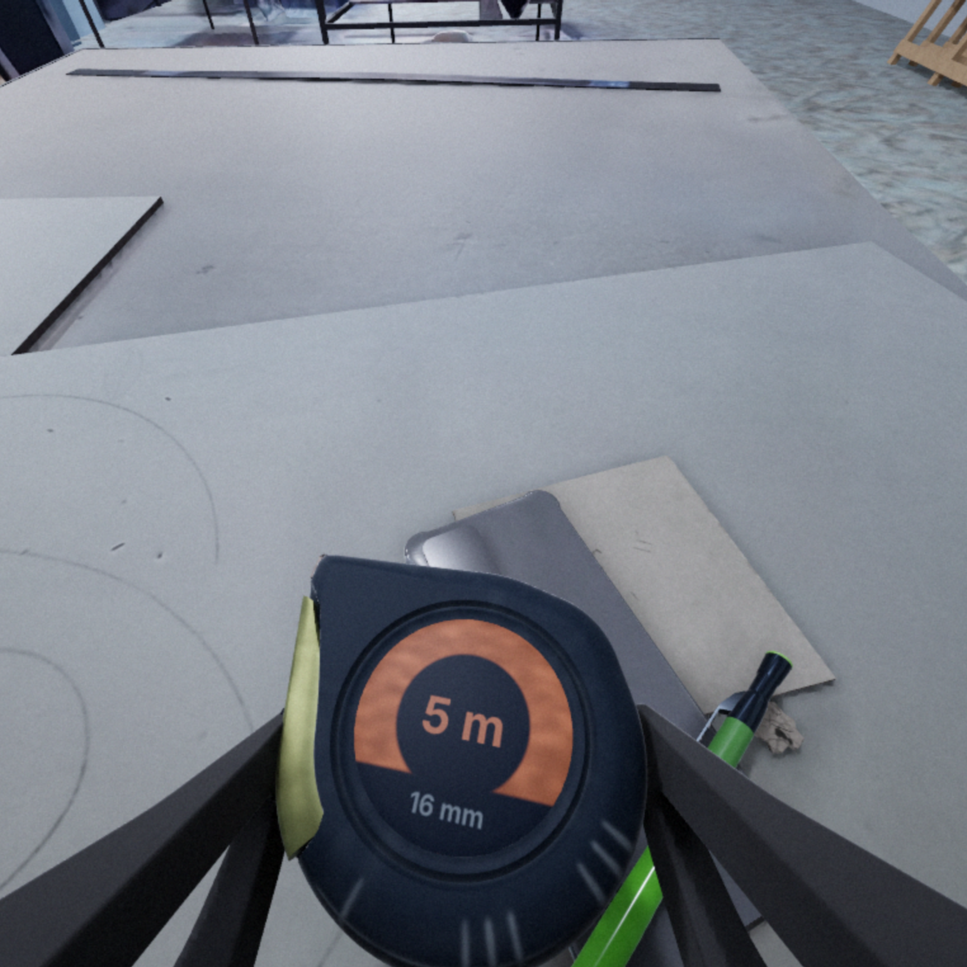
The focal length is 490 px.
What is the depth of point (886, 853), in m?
0.15
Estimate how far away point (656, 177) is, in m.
0.52
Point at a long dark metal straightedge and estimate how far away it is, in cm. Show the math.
Position in the image: (283, 75)
Endpoints: (74, 70), (719, 86)
Apparent size = √((719 - 74)² + (86 - 70)²) = 645 px
Real size ≈ 105.9 cm
Depth = focal length × real size / apparent size = 490 × 105.9 / 645 = 80.5 cm
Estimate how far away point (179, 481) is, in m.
0.26
